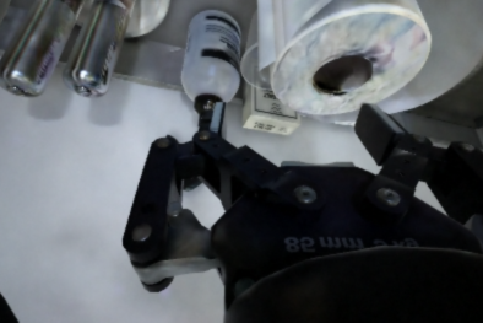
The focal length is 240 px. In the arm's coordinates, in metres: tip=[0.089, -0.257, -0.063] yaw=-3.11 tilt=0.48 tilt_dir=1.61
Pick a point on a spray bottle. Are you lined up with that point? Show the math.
Spray bottle: pixel (199, 81)
Going straight down, the gripper lands at: (287, 77)
Gap right in the image ≈ -0.101 m
Gap up in the image ≈ -0.158 m
Image right, in the arm's axes = (cos(yaw), sin(yaw)) = (cos(-3.11), sin(-3.11)) = (-1.000, -0.032)
Image up, in the arm's axes = (-sin(yaw), cos(yaw)) = (0.032, -1.000)
Move = gap right × image right + gap up × image up = -0.101 × (-1.000, -0.032) + (-0.158) × (0.032, -1.000) = (0.096, 0.161) m
Target = tip + move = (0.089, -0.257) + (0.096, 0.161) = (0.185, -0.096) m
Distance to move = √(0.096² + 0.161²) = 0.187 m
Lined up (within 0.02 m)? 0.187 ≥ 0.02, so no
